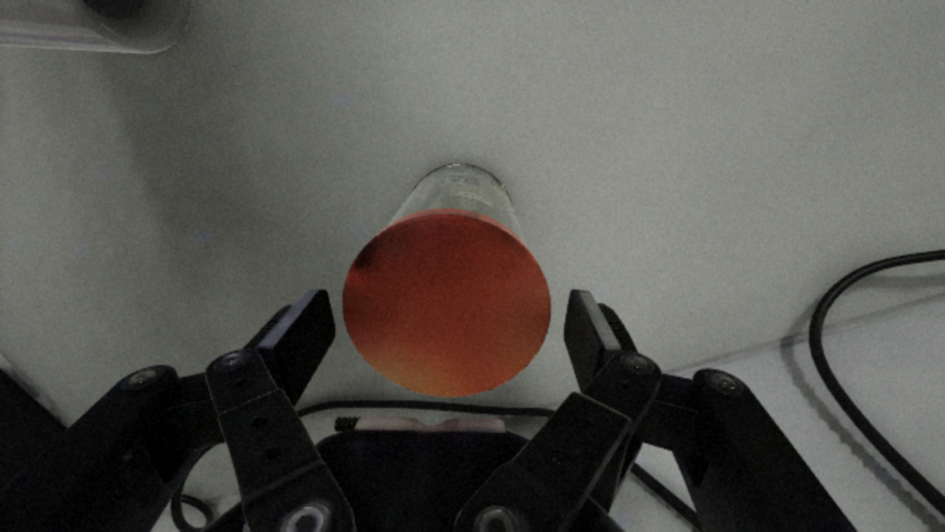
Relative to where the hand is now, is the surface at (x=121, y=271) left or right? left
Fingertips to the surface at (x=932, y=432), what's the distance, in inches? 11.4
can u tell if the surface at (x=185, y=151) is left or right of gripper left
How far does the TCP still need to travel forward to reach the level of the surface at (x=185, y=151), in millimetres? 120
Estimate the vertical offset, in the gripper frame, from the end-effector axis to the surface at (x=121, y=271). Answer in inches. down: 1.8
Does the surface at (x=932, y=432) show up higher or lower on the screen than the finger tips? lower
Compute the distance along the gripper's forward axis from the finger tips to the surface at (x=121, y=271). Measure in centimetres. 11.9
